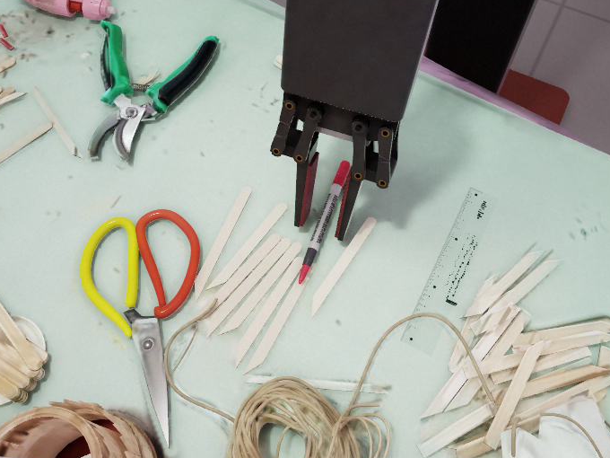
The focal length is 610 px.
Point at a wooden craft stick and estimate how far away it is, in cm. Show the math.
Pixel: (248, 340)
Edges: (236, 356), (301, 256)
Apparent size = sqrt((301 - 236)^2 + (356 - 256)^2) = 119 px
Actual size: about 10.0 cm
Depth = focal length * actual size / apparent size = 610 * 10.0 / 119 = 51.3 cm
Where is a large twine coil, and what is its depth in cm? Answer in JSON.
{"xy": [326, 444], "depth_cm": 43.3}
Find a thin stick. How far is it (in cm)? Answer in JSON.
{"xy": [12, 152], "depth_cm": 59.2}
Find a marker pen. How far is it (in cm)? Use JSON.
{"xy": [318, 233], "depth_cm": 53.6}
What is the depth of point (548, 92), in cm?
151.5
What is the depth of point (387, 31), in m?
0.388
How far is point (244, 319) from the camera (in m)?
0.507
